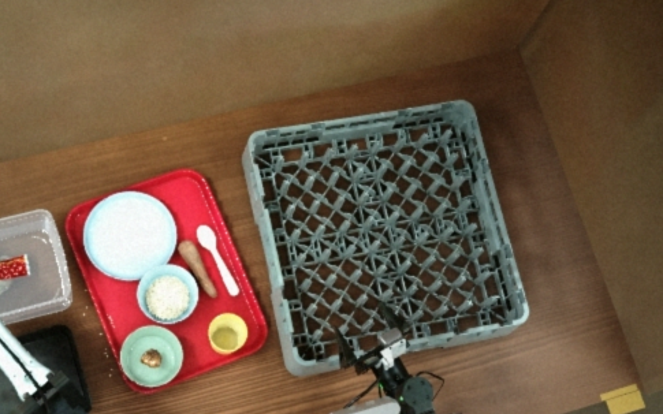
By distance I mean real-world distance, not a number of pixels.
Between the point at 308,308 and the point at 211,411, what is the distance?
0.280m

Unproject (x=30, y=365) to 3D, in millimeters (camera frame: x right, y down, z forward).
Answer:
(-489, 258, 1879)

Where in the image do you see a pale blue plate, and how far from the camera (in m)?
(116,249), 2.331 m

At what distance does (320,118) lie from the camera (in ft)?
8.195

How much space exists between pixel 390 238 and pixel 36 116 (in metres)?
0.765

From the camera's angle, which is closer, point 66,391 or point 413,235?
point 66,391

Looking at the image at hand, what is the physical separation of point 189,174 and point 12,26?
0.653 m

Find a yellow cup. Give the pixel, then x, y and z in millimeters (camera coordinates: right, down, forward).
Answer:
(230, 334), at (-203, 255, 2318)

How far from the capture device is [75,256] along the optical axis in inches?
90.68

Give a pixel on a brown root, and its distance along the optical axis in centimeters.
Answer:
(190, 256), 232.5 centimeters

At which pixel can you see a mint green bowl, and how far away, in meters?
(140, 338), 2.280 meters

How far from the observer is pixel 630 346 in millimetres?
2448

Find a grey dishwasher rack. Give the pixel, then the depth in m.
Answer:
(488, 223), 2.434 m

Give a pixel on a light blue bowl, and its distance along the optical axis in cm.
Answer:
(171, 269), 230.9 cm

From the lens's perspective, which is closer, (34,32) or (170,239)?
(34,32)

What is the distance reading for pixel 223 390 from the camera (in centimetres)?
229.3

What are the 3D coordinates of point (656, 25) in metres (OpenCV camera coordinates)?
(0.578, -0.323, 2.049)

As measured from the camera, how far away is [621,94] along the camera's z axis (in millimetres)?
2230

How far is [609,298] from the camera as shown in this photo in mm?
2483

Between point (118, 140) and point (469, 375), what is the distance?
878 mm

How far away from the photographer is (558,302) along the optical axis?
8.076 ft

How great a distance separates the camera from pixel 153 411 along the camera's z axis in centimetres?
225.9

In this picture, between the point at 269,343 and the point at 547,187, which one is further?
the point at 547,187
